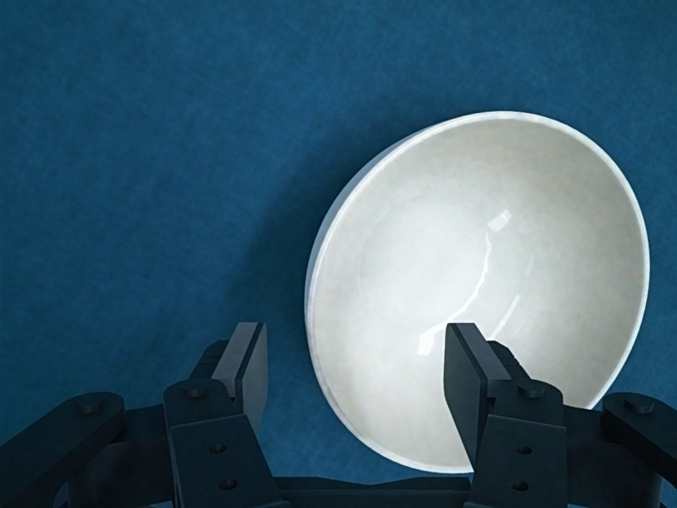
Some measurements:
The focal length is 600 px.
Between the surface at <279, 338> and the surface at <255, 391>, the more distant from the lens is the surface at <279, 338>.
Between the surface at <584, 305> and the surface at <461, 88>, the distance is 3.7 inches.
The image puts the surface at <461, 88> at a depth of 9.1 inches.
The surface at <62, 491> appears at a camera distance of 20.8 inches.
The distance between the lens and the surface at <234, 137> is 8.4 inches.
